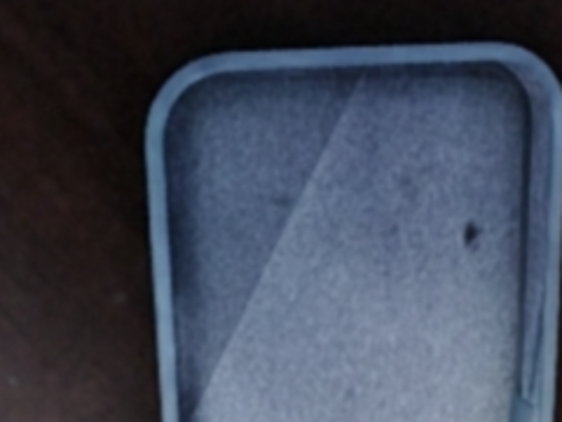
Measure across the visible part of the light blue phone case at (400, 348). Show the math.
Actual size ≈ 7.6 cm
Edge pixels: (156, 348), (557, 348)
Apparent size = 557 − 156 = 401 px
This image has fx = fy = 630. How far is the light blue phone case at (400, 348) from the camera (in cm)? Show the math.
Distance from the camera = focal length × actual size ÷ apparent size = 630 × 7.6 ÷ 401 = 11.9 cm
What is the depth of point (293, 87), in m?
0.117
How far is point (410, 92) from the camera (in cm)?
12.0
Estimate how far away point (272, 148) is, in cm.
11.9
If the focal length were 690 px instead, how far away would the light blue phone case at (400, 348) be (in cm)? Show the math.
Distance from the camera = focal length × actual size ÷ apparent size = 690 × 7.6 ÷ 401 = 13.1 cm
